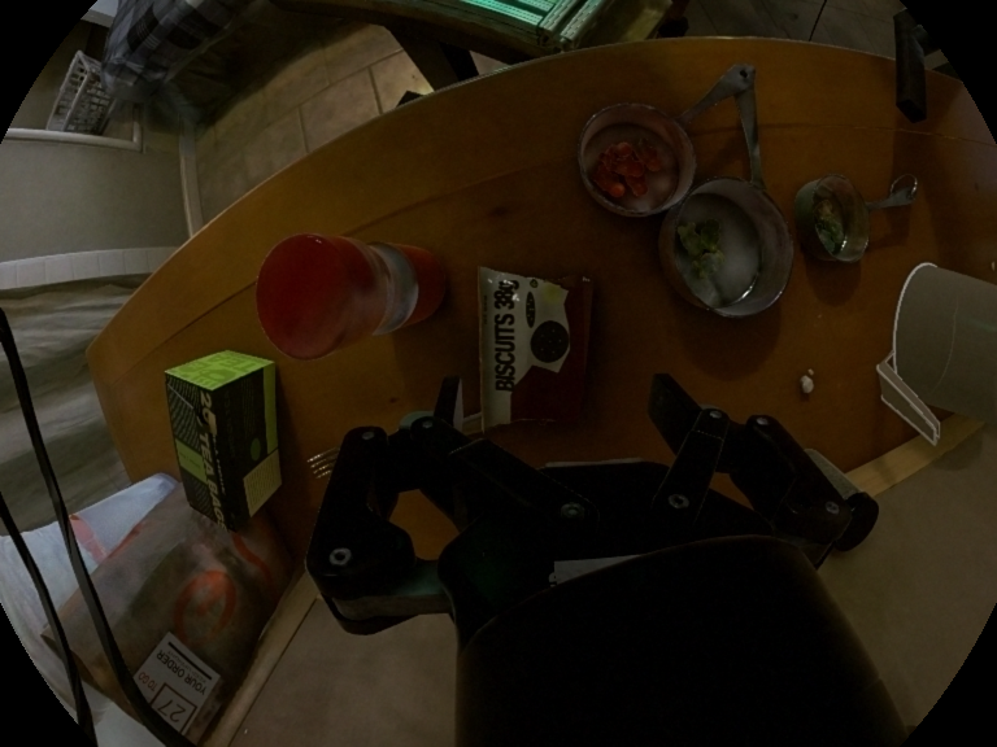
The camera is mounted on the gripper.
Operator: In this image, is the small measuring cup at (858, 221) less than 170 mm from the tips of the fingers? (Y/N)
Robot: N.
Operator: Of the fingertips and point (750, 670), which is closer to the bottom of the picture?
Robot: Point (750, 670).
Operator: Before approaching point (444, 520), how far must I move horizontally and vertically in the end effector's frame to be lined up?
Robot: Left: 72 mm; down: 165 mm.
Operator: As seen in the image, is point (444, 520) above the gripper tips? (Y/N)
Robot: N.
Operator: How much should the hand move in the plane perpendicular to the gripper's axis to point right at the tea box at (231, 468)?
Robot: Left: 224 mm; down: 81 mm.
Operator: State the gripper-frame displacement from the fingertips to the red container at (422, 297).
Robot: Left: 69 mm; up: 29 mm; forward: 51 mm.
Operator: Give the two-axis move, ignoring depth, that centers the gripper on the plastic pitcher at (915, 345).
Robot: Right: 323 mm; up: 25 mm.
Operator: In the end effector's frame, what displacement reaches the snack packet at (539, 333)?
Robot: Left: 2 mm; up: 7 mm; forward: 51 mm.
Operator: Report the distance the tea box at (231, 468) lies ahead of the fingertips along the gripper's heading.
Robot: About 21 mm.
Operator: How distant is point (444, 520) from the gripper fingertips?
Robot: About 193 mm.
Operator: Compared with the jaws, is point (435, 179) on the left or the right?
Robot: Left.
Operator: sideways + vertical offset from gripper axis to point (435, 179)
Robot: Left: 68 mm; up: 102 mm.
